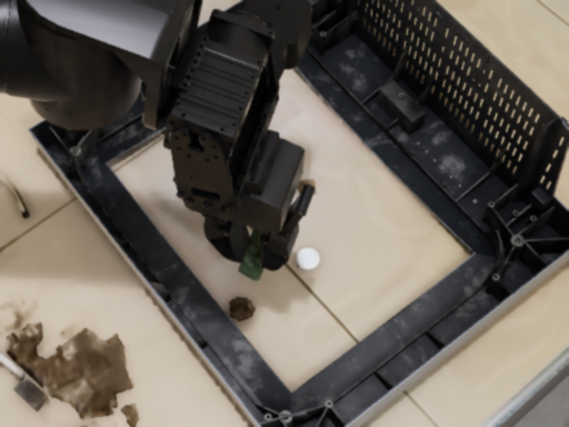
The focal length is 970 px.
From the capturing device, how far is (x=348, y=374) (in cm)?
83.4

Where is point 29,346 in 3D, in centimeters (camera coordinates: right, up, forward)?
(-22.1, -11.5, 84.4)

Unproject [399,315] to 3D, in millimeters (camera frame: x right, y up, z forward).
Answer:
(101, -89, 856)

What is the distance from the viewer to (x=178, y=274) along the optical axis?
877 mm

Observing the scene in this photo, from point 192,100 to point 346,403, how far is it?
1.149 feet

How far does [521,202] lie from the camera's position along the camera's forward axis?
913 mm

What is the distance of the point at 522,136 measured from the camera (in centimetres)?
84.9

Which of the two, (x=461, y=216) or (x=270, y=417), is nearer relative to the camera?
(x=270, y=417)

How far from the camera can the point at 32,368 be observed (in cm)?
83.4

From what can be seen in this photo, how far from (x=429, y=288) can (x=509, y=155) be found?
5.63 inches

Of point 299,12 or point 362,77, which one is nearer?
point 299,12

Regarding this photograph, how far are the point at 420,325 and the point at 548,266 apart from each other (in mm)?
121

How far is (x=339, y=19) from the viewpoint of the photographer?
1002mm

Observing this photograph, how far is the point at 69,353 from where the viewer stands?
0.84 metres

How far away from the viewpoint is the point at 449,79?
0.90 metres

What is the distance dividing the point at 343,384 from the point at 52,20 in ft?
1.41

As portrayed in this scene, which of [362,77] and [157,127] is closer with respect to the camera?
[157,127]
